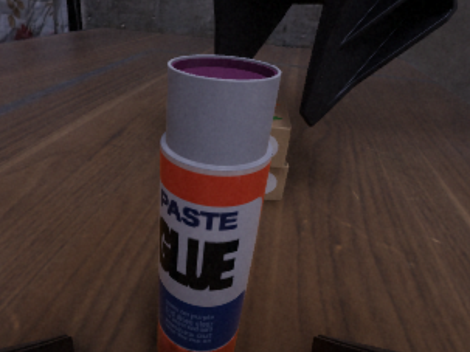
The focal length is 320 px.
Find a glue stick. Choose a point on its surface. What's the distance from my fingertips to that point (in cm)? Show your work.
Where the fingertips would meet: pixel (192, 347), depth ≈ 9.8 cm
Glue stick: pixel (224, 179), depth ≈ 6.6 cm
Forward = object depth - fingertip depth = 6.6 - 9.8 = -3.2 cm
Right of the fingertips ≈ 0.6 cm
Down from the fingertips ≈ -5.4 cm
Straight-line distance = √(forward² + right² + down²) = √((-3.2)² + 0.6² + (-5.4)²) = 6.3 cm
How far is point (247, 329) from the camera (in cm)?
11.9
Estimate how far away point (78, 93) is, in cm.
35.4
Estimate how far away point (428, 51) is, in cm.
68.2
